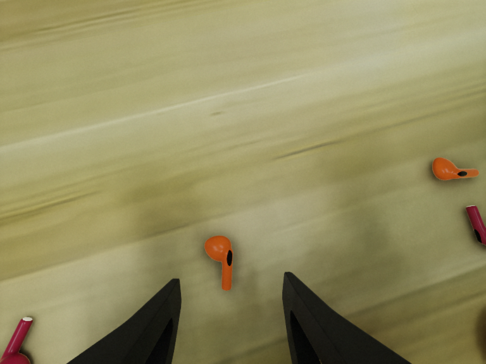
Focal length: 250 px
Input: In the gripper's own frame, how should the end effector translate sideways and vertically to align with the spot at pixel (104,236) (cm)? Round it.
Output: The sideways and vertical offset from the gripper's axis to the spot at pixel (104,236) is 8 cm left and 1 cm down.
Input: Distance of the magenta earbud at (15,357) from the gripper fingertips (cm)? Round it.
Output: It measures 13 cm.
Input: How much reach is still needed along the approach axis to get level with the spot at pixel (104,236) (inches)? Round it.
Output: Around 2 in forward.
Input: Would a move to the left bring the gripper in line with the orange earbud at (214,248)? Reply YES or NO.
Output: YES
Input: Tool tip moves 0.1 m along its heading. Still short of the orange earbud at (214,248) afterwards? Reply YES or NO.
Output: NO
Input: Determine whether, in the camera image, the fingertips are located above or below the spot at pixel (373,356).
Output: The fingertips appear above the spot at pixel (373,356) in the camera image.
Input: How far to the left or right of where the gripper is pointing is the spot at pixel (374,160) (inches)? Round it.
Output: 4 in right to line up with the spot at pixel (374,160).
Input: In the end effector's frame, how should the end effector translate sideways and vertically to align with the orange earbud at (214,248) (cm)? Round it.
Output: In the tool frame, pointing the fingers straight at the orange earbud at (214,248) calls for a shift of 1 cm left and 1 cm down.
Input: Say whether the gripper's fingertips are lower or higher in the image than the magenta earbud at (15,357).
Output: The gripper's fingertips are higher in the image.
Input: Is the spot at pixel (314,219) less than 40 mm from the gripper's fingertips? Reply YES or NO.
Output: NO
